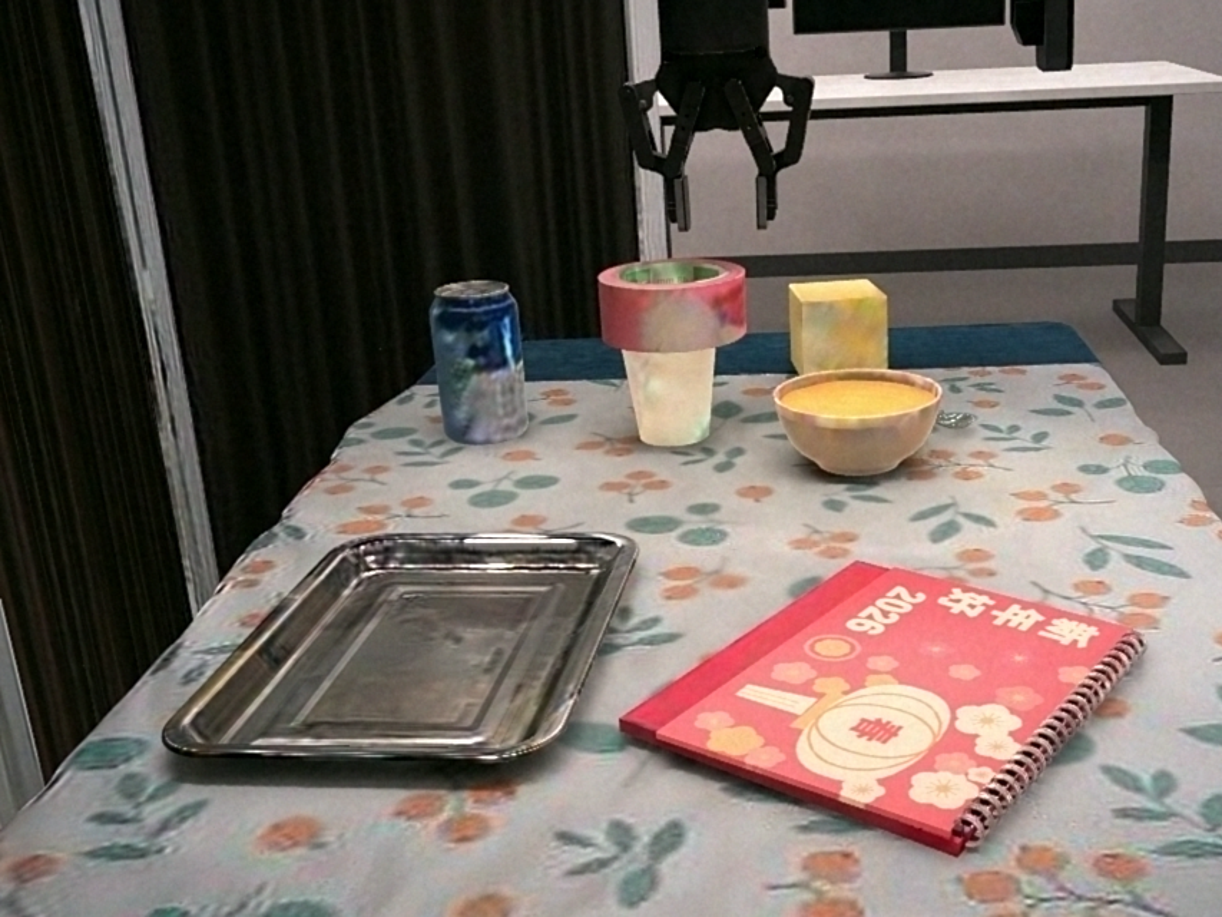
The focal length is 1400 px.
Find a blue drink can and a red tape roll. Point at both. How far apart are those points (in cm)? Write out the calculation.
Blue drink can: at (466, 324), depth ≈ 103.3 cm
Red tape roll: at (648, 303), depth ≈ 97.2 cm
Difference in the image plane ≈ 13.8 cm
Depth difference = 103.3 - 97.2 = 6.1 cm
Distance = sqrt(difference in the image plane^2 + depth difference^2) = sqrt(13.8^2 + 6.1^2) = 15.1 cm
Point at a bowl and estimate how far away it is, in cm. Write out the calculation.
Pixel: (833, 439)
Edges: (781, 422), (935, 422)
Apparent size = 935 - 781 = 154 px
True size ≈ 10.5 cm
Distance = focal length * true size / apparent size = 1400 * 10.5 / 154 = 95.5 cm
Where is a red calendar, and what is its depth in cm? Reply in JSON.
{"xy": [917, 737], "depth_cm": 61.4}
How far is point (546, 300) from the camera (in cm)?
136.4
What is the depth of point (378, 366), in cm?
132.4
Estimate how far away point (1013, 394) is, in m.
1.13
